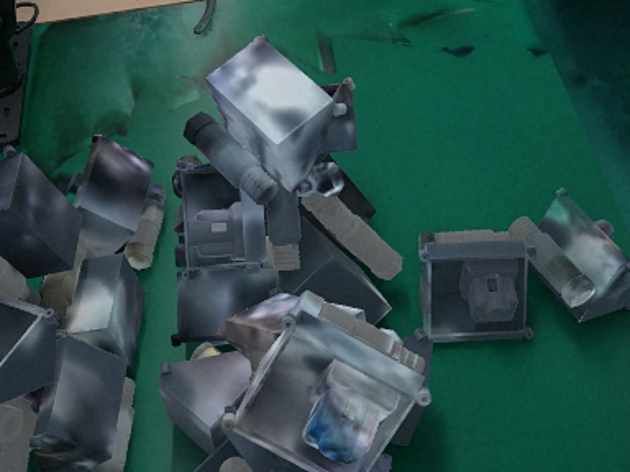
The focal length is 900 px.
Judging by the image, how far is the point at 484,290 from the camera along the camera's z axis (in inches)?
30.38

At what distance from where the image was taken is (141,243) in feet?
2.745

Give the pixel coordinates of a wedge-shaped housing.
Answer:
(20, 218)

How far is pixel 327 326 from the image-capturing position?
53.3cm

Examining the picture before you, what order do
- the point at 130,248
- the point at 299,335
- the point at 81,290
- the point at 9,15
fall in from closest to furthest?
the point at 299,335, the point at 81,290, the point at 130,248, the point at 9,15

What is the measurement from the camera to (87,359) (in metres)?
0.697

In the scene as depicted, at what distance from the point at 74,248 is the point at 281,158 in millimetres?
199

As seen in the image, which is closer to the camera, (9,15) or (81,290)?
(81,290)

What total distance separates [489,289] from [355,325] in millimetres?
234

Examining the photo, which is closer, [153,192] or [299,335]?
[299,335]

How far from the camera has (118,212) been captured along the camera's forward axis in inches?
31.56

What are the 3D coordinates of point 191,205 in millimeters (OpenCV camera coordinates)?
(-106, -26, 764)

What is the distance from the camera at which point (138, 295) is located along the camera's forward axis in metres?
0.803

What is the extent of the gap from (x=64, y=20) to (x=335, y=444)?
2.459 ft

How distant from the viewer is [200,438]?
70.8 centimetres

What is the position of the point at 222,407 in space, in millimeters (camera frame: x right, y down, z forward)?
(-69, 127, 664)

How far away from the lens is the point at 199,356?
69.7 centimetres

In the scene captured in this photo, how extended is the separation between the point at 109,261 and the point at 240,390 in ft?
0.626
